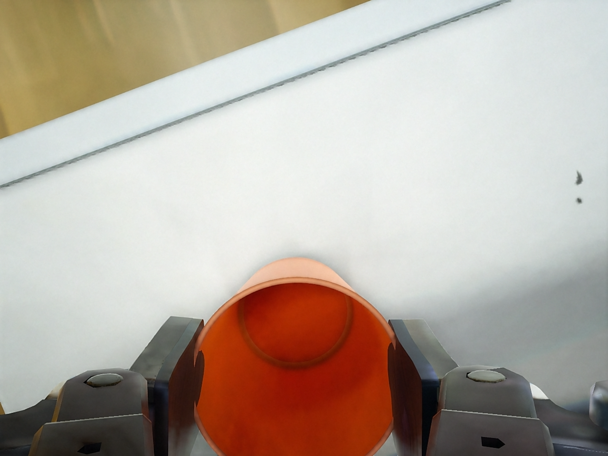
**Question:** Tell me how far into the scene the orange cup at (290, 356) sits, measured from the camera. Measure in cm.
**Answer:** 18.1

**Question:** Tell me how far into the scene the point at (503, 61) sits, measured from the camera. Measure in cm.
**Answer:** 17.2

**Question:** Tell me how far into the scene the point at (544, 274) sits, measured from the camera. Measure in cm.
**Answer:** 17.9

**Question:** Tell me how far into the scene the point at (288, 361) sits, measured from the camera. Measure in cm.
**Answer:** 18.1

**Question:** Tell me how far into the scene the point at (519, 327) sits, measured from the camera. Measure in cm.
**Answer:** 18.1

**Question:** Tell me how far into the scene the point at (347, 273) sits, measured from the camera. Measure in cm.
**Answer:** 17.8

